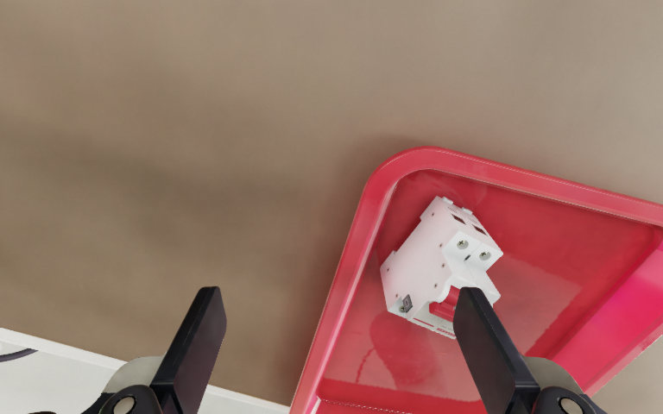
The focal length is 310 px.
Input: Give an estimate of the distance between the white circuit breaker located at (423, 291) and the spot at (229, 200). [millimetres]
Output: Roughly 150 millimetres.
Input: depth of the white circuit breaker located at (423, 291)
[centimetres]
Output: Roughly 18.9 centimetres.
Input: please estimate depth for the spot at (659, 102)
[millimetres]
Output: Roughly 194 millimetres.
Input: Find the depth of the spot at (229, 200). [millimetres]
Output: Roughly 231 millimetres.
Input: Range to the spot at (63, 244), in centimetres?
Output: Roughly 25.3 centimetres.
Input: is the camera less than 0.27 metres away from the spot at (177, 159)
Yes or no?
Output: Yes.
